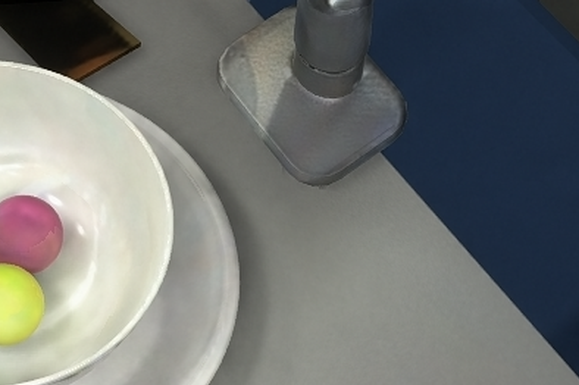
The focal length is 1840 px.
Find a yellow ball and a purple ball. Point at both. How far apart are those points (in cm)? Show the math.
Yellow ball: at (11, 306), depth ~ 85.9 cm
Purple ball: at (12, 237), depth ~ 87.6 cm
Gap in the image plane ~ 3.3 cm
Depth gap = 87.6 - 85.9 = 1.7 cm
Distance = sqrt(gap in the image plane**2 + depth gap**2) = sqrt(3.3**2 + 1.7**2) = 3.7 cm
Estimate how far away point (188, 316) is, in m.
0.900
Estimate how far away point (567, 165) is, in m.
1.310
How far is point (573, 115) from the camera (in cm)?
133.0
